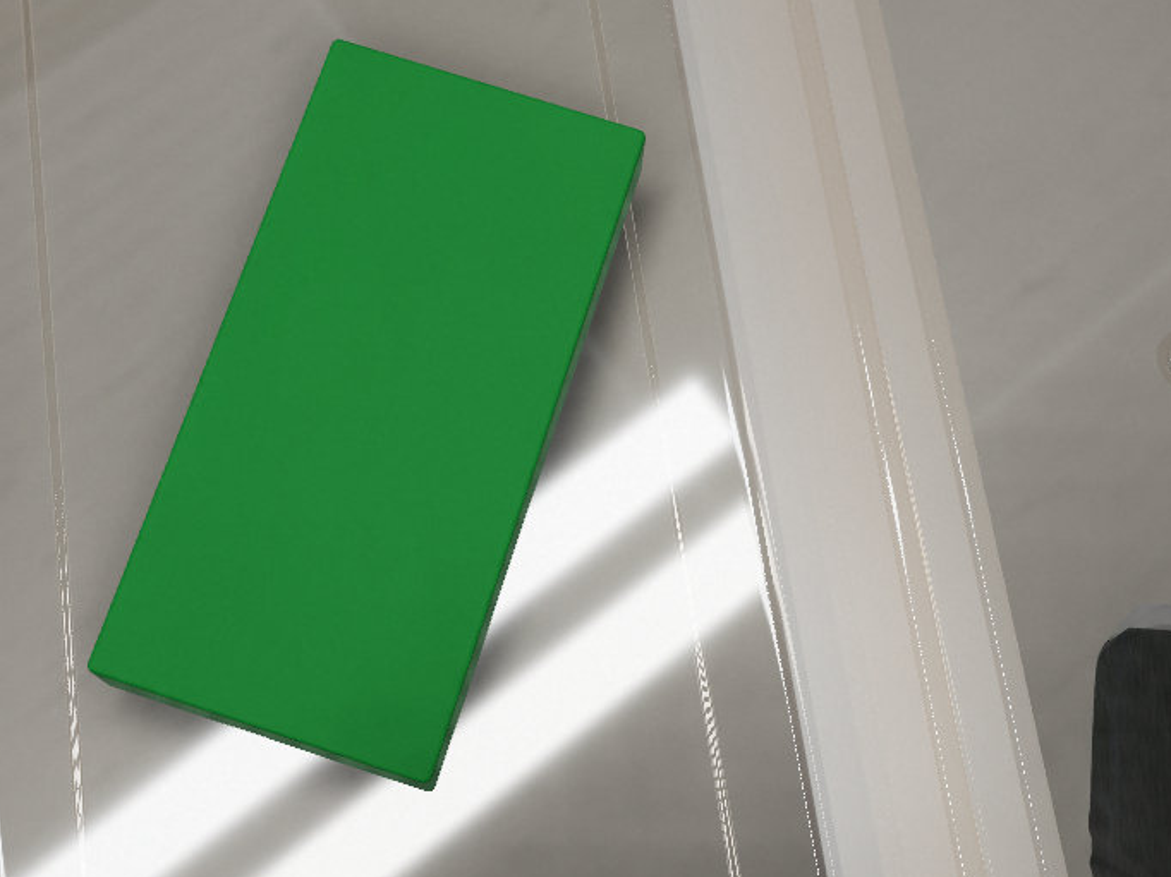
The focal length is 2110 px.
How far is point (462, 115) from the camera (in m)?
0.20
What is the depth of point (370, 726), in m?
0.18
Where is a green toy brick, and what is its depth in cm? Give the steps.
Location: (376, 464)
Edges: (258, 736), (476, 80)
Size in the image = sqrt((476 - 258)^2 + (736 - 80)^2) = 691 px
Actual size ≈ 6.4 cm
Depth = focal length * actual size / size in the image = 2110 * 6.4 / 691 = 19.5 cm
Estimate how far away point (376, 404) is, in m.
0.19
